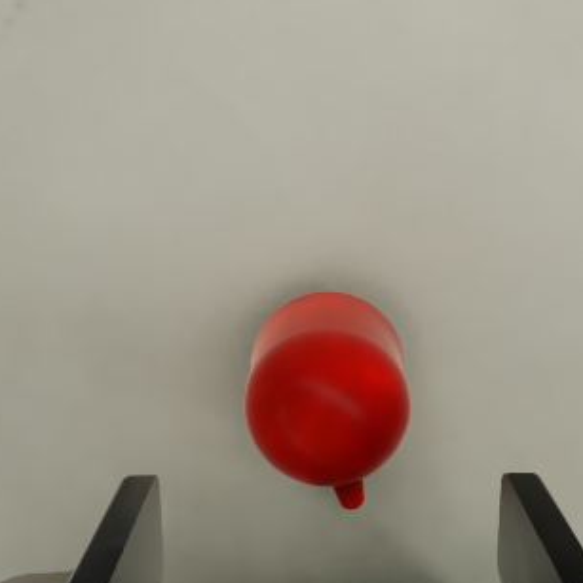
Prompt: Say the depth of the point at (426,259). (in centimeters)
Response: 22.7 centimeters.

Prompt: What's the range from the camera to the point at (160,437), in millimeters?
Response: It's 242 millimeters away.

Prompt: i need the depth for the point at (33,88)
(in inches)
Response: It's 8.7 inches away.

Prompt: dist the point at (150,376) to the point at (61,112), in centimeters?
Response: It's about 8.1 centimeters.

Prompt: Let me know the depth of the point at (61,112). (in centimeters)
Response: Approximately 22.2 centimeters.

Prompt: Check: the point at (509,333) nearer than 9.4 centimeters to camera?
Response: No.

